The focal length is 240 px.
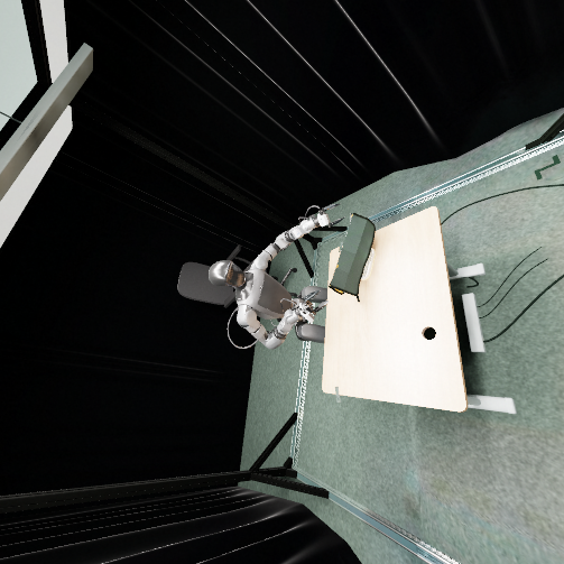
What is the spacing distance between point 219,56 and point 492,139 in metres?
1.847

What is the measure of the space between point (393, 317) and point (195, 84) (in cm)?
206.3

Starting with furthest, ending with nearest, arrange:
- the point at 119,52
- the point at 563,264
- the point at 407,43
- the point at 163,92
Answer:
1. the point at 163,92
2. the point at 119,52
3. the point at 407,43
4. the point at 563,264

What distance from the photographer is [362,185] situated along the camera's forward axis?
2353 millimetres

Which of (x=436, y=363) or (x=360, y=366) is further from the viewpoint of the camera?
(x=360, y=366)

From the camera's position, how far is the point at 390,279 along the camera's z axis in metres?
1.091

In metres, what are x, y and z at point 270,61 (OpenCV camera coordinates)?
(-0.065, -1.379, 1.530)

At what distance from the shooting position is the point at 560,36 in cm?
108.4

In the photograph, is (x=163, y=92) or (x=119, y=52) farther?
(x=163, y=92)

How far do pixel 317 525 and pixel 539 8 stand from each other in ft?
9.546

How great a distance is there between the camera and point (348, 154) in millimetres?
2105

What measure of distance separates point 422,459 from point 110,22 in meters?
3.150

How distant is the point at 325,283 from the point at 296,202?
1038mm

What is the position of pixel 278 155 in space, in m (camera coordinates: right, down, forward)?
(-0.023, -1.163, 2.247)

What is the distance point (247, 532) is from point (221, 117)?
2.863 m

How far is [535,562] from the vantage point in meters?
0.925

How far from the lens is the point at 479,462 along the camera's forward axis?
44.60 inches

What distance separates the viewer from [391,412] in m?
1.508

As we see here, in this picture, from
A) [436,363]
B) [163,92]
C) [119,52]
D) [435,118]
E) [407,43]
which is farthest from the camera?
[163,92]

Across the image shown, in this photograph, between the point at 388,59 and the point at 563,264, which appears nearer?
the point at 563,264

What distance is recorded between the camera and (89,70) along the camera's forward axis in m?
1.086

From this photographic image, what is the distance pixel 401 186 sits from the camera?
2016mm

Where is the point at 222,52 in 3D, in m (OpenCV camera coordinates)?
(-0.366, -1.437, 1.533)
